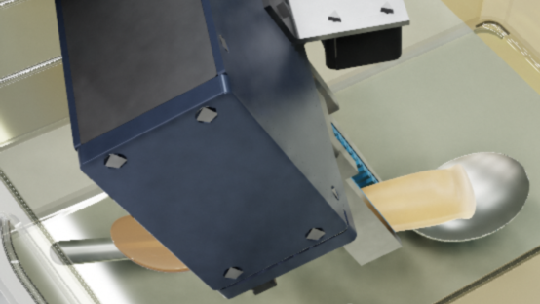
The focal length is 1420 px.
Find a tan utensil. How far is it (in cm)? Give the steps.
Position in the image: (411, 201)
Edges: (413, 173), (425, 226)
Size in the image = √((425 − 413)² + (226 − 173)²) = 54 px
Actual size ≈ 2.0 cm
Distance from the camera = focal length × actual size / size in the image = 1420 × 2.0 / 54 = 52.6 cm
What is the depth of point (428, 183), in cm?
50.7
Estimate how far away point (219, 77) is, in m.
0.338
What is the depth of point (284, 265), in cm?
39.2
